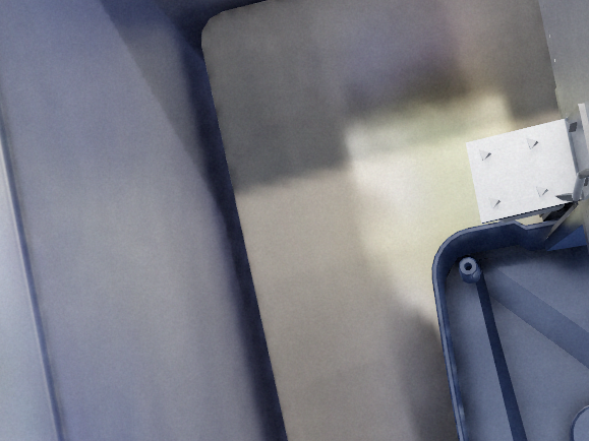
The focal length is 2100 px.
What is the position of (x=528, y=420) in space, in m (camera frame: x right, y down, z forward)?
(0.087, 0.075, 0.782)

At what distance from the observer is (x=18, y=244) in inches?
22.38

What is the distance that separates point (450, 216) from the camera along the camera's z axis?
855 millimetres

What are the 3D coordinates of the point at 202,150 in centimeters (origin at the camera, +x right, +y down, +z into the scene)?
(-3.8, -2.9, 87.2)

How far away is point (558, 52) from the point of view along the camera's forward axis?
0.676m

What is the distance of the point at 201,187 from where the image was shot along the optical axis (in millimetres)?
848

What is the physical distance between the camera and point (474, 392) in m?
0.776

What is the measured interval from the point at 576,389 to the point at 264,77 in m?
0.194

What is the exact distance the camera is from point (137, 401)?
2.129 ft

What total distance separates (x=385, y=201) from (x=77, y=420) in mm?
306

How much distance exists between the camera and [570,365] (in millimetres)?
787

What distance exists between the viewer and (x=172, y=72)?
84.8 centimetres

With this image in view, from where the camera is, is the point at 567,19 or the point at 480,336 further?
the point at 480,336

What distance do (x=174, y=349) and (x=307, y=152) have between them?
172mm

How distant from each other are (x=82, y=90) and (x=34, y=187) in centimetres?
9.6

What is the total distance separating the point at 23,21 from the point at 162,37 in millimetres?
220

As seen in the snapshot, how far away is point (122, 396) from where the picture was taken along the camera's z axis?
63.2 cm

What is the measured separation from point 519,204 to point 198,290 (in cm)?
16.2

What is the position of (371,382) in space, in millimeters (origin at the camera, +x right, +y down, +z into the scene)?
(31, 65, 847)
